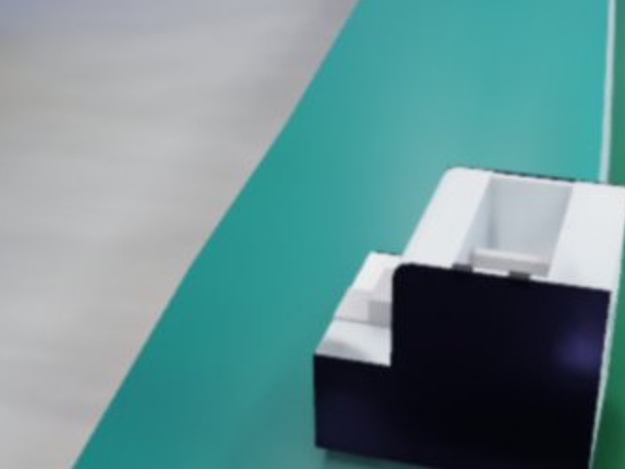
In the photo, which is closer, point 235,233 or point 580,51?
point 235,233

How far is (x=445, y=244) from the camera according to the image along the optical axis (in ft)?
2.282

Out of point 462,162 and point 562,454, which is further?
point 462,162

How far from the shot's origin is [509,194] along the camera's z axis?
777 mm

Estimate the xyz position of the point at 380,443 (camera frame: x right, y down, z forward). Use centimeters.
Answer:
(4.2, 12.9, 74.4)

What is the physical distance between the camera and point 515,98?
1294 mm

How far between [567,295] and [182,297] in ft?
1.250

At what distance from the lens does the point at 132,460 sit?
77.5cm

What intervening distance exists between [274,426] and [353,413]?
0.083 m

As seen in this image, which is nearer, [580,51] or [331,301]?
[331,301]

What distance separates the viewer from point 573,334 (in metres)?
0.665

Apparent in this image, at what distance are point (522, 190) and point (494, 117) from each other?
489mm

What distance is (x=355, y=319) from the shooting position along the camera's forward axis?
0.757 m

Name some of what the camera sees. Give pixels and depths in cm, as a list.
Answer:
- screw feeder box (515, 310): 66.9 cm

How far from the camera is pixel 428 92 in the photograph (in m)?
1.311

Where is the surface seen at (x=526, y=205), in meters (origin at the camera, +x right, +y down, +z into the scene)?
(0.138, -0.019, 0.777)

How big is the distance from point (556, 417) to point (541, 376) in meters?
0.029

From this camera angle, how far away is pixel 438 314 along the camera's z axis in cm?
68.6
